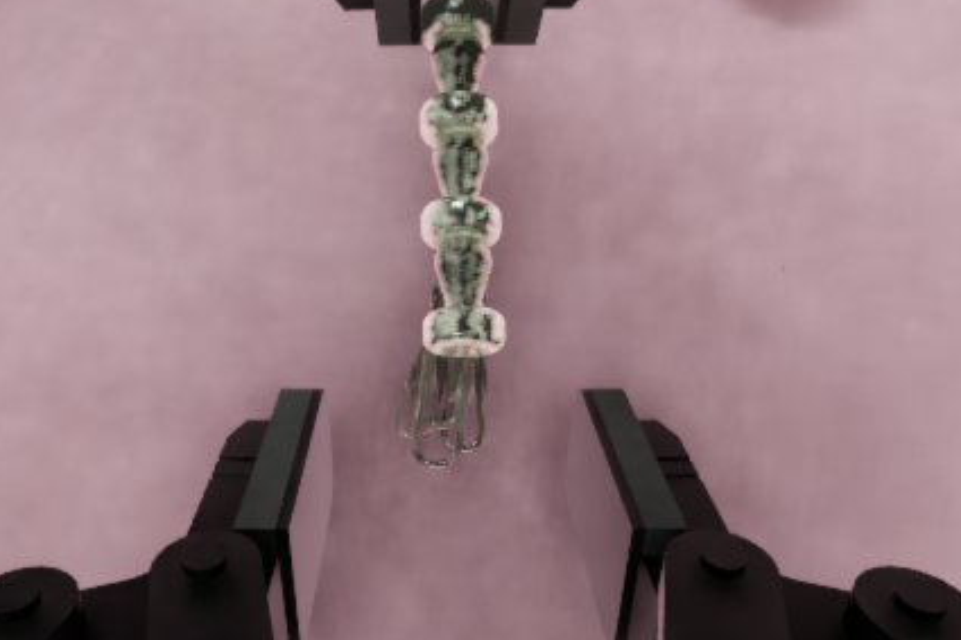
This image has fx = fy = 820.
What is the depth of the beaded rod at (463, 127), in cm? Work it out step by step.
True size ~ 1.1 cm
Edge pixels: (420, 129), (496, 127)
Size in the image = sqrt((496 - 420)**2 + (129 - 127)**2) = 76 px
Depth = focal length * true size / size in the image = 820 * 1.1 / 76 = 11.9 cm
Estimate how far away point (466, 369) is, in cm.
12.4
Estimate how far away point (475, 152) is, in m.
0.118
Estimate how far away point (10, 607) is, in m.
0.082
